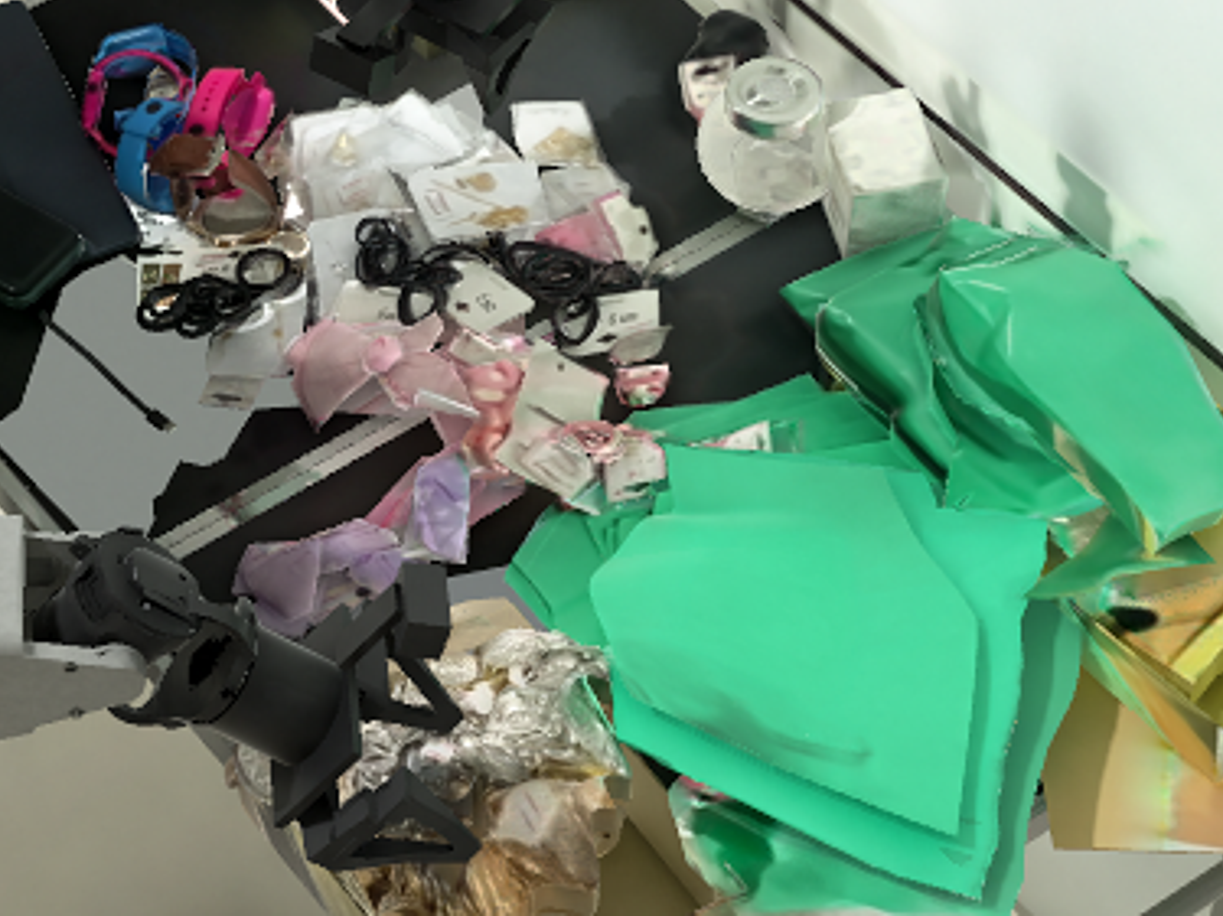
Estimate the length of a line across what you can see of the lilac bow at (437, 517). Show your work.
Actual size ~ 6.4 cm
Endpoints: (433, 560), (443, 456)
Size in the image = sqrt((443 - 433)**2 + (560 - 456)**2) = 104 px
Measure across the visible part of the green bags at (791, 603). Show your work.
Actual size ~ 21.4 cm
Endpoints: (627, 538), (974, 676)
Size in the image = sqrt((974 - 627)**2 + (676 - 538)**2) = 373 px
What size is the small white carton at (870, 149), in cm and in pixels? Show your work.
Actual size ~ 9.4 cm
Endpoints: (853, 98), (901, 237)
Size in the image = sqrt((901 - 853)**2 + (237 - 98)**2) = 147 px
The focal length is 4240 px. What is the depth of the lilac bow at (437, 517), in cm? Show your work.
Distance from the camera = focal length * actual size / size in the image = 4240 * 6.4 / 104 = 260.9 cm
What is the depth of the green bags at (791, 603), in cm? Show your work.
Distance from the camera = focal length * actual size / size in the image = 4240 * 21.4 / 373 = 243.3 cm
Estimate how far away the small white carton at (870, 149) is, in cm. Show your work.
Distance from the camera = focal length * actual size / size in the image = 4240 * 9.4 / 147 = 271.1 cm
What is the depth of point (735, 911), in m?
2.258
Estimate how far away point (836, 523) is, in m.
2.449
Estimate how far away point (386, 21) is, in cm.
244.6
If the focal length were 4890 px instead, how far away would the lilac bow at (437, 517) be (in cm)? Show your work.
Distance from the camera = focal length * actual size / size in the image = 4890 * 6.4 / 104 = 300.9 cm
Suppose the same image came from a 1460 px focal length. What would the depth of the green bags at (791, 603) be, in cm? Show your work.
Distance from the camera = focal length * actual size / size in the image = 1460 * 21.4 / 373 = 83.8 cm
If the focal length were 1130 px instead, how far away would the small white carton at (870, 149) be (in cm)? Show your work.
Distance from the camera = focal length * actual size / size in the image = 1130 * 9.4 / 147 = 72.3 cm
